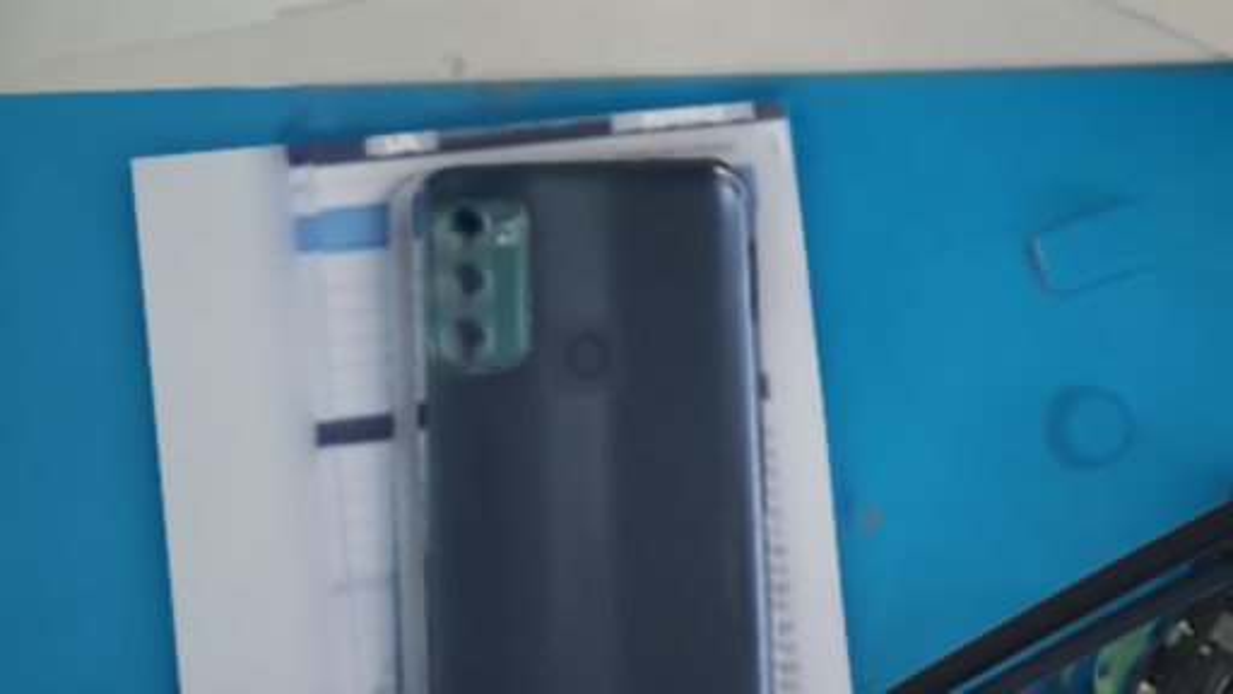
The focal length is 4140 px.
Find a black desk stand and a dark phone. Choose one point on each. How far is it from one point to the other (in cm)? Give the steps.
Black desk stand: pixel (945, 678), depth ≈ 73.6 cm
Dark phone: pixel (586, 574), depth ≈ 91.2 cm
Gap across the image ≈ 6.6 cm
Depth gap = 91.2 − 73.6 = 17.6 cm
Total distance = √(gap across the image² + depth gap²) = √(6.6² + 17.6²) = 18.8 cm
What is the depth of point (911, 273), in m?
0.928
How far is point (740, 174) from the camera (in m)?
0.924
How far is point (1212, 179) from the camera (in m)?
0.930
